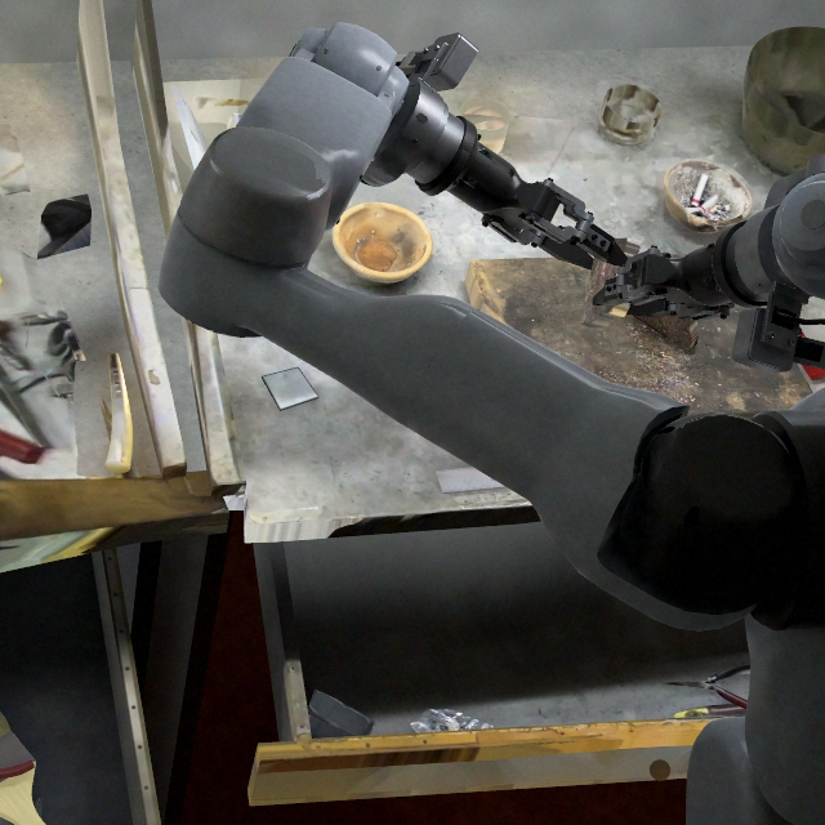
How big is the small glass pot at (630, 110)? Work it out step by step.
Real size ≈ 6.2 cm
Edge pixels: (602, 106), (657, 125)
Apparent size = √((657 − 602)² + (125 − 106)²) = 58 px
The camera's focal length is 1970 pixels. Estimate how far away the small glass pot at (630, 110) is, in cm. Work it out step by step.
Distance = focal length × real size / apparent size = 1970 × 6.2 / 58 = 210.6 cm
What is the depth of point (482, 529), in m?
2.015
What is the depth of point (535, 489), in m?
1.198
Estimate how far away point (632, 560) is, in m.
1.189
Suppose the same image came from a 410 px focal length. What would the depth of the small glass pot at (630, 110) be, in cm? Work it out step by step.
Distance = focal length × real size / apparent size = 410 × 6.2 / 58 = 43.8 cm
